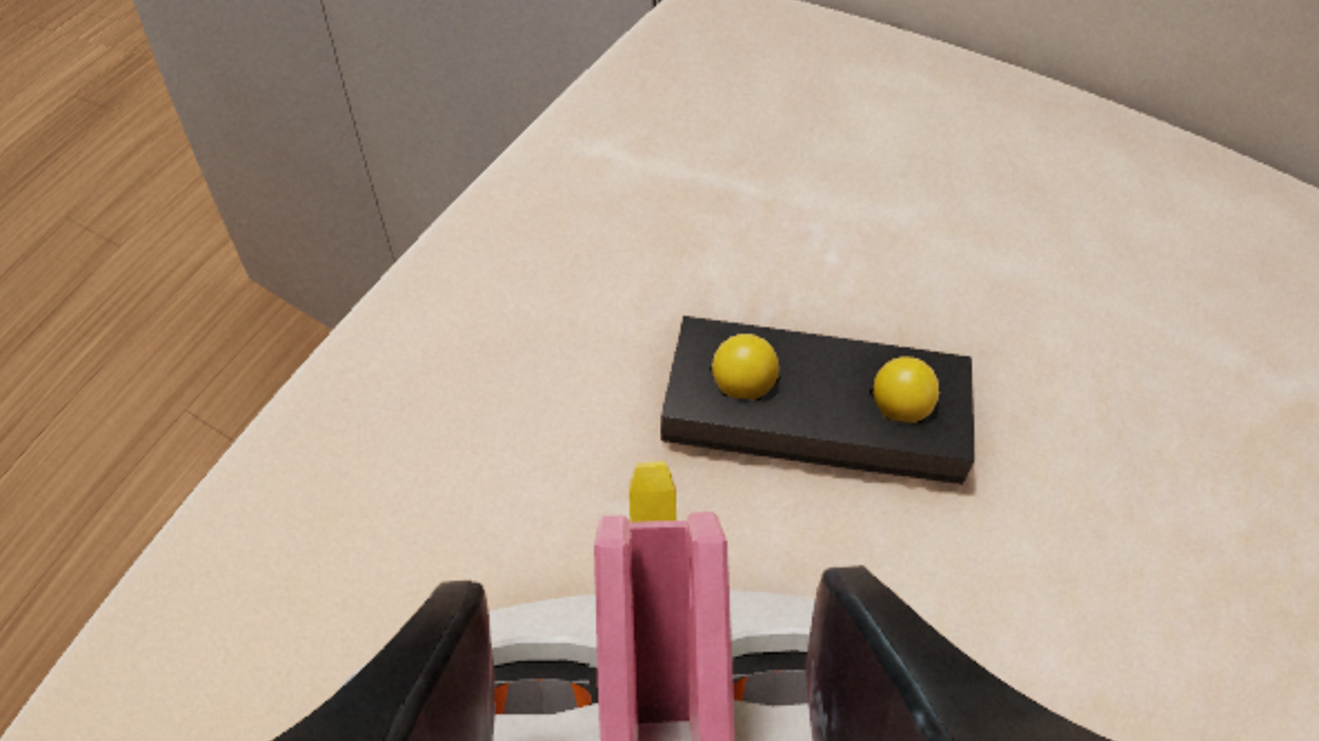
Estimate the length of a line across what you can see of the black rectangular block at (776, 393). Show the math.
Physical size ≈ 8.4 cm
Edge pixels: (670, 378), (973, 421)
Apparent size = √((973 - 670)² + (421 - 378)²) = 306 px
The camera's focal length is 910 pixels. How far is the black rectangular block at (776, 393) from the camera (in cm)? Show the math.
Distance from the camera = focal length × physical size / apparent size = 910 × 8.4 / 306 = 25.0 cm
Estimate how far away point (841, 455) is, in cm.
23.4
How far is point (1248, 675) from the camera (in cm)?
19.3
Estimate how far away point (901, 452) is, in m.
0.228
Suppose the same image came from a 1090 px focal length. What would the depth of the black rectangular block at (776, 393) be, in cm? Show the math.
Distance from the camera = focal length × physical size / apparent size = 1090 × 8.4 / 306 = 29.9 cm
